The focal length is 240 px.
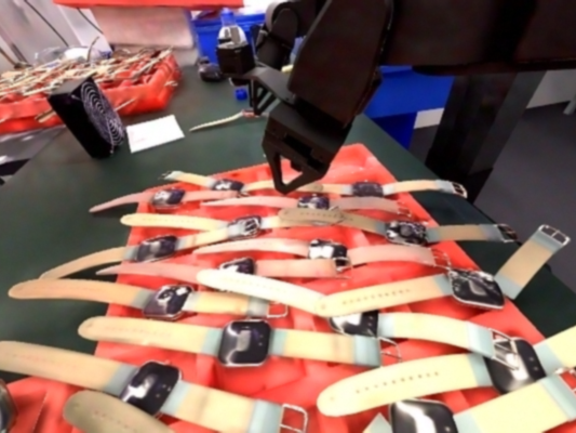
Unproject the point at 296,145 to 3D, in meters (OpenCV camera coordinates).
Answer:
(0.009, -0.065, 0.225)

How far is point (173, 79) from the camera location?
2.753 feet

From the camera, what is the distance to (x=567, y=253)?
103.0cm

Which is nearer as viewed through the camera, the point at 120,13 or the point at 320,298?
the point at 320,298

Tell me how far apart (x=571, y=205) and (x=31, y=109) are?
2.25 metres

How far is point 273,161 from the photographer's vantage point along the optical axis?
246 millimetres

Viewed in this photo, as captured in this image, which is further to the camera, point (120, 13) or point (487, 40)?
point (120, 13)

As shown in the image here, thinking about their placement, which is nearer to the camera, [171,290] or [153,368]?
[153,368]

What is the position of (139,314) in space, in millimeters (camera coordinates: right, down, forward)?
(-146, 97, 254)

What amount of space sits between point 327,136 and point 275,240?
0.398 ft

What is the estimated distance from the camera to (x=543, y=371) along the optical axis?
16.4cm

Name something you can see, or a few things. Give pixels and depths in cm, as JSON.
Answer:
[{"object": "red tray", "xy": [31, 123], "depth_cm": 68.7}, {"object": "cream watch", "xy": [202, 180], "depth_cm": 37.7}]

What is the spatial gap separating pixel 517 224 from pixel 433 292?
1.43m

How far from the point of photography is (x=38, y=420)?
0.19m

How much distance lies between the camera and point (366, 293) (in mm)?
211

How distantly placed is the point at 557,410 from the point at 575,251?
1.46 metres

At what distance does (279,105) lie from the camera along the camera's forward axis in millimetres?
211

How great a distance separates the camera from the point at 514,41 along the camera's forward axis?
0.13m
